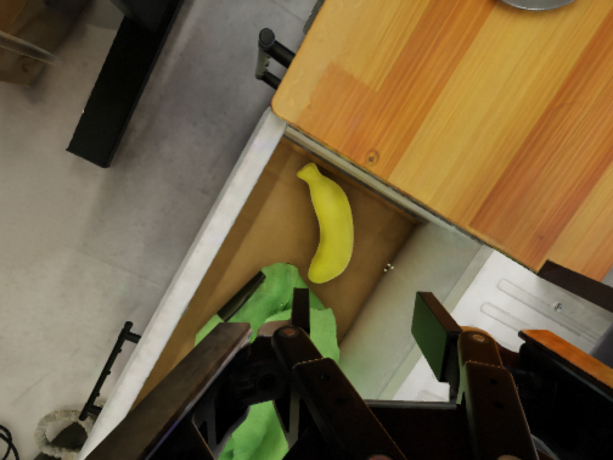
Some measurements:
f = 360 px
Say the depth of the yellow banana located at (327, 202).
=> Approx. 26.2 centimetres.
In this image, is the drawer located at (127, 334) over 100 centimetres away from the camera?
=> Nope.
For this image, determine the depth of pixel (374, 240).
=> Approx. 31.7 centimetres.
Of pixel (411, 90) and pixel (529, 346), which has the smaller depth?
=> Pixel (529, 346).
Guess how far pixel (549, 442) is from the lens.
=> Approx. 11.2 centimetres.
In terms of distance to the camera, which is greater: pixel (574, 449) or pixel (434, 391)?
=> Pixel (434, 391).
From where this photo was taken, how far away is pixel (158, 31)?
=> Approx. 62.8 centimetres.
